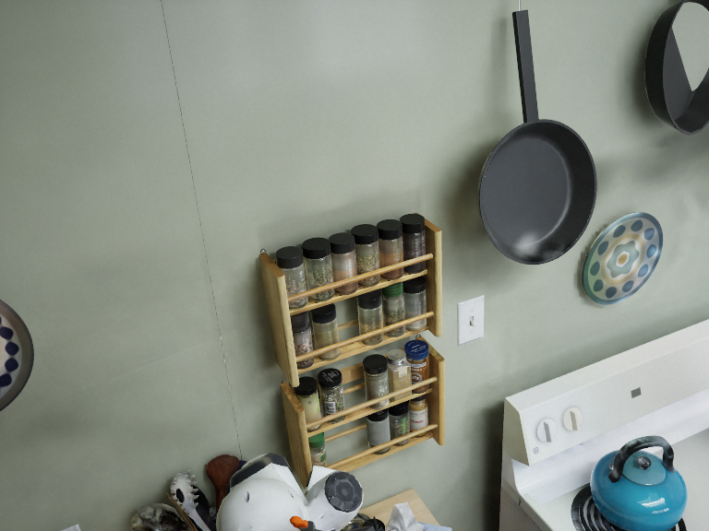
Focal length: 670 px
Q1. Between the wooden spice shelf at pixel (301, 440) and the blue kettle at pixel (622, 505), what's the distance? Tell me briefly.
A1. approx 2.3 feet

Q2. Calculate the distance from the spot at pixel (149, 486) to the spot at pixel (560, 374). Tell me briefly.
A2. The distance is about 3.3 feet.

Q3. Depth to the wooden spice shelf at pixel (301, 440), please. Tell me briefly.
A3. Maybe 4.2 feet.

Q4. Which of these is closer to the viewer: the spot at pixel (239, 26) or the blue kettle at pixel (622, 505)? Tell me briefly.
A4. The closer one is the spot at pixel (239, 26).

